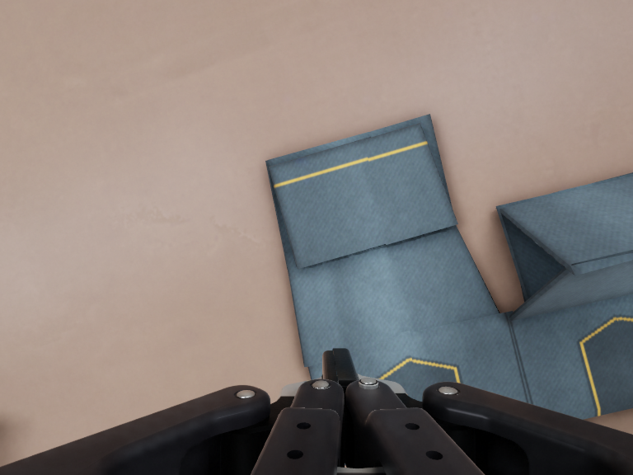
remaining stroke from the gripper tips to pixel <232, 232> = 15.4 cm
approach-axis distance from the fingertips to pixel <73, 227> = 15.9 cm
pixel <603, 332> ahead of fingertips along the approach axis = 13.4 cm
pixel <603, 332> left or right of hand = right
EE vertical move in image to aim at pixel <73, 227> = up
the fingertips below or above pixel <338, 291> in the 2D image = below
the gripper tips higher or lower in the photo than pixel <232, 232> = lower
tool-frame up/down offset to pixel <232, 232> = up: 6.1 cm
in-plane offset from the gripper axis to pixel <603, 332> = right: 20.6 cm and down: 1.4 cm
